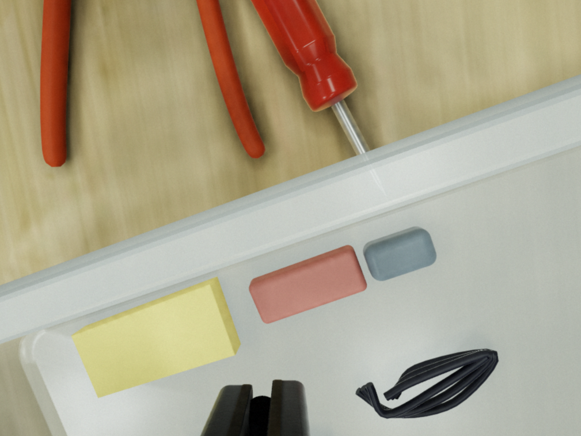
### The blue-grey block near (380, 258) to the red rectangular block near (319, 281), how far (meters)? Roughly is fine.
0.03 m or so.

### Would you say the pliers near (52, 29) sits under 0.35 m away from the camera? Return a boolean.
true

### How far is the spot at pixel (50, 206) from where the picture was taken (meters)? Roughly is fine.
That's 0.22 m.

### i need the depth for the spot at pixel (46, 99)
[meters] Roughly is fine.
It's about 0.20 m away.

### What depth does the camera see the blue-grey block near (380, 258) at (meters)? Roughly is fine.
I'd say 0.19 m.

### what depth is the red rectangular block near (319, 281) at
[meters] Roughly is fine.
Estimated at 0.20 m.

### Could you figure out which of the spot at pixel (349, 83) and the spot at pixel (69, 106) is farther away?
The spot at pixel (69, 106) sits farther back.

